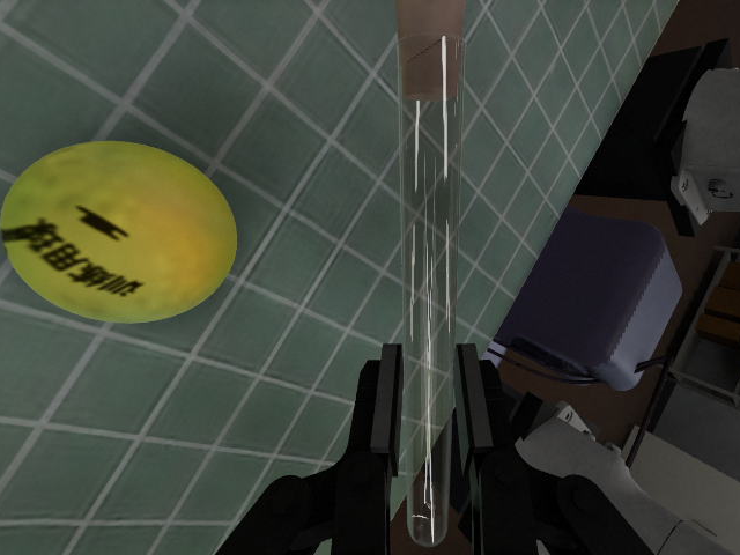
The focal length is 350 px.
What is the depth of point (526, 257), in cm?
33.4
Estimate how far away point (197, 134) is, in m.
0.162
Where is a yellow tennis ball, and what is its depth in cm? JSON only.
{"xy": [60, 226], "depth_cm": 9.9}
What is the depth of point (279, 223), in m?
0.193
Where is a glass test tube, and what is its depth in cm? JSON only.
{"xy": [431, 109], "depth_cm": 9.3}
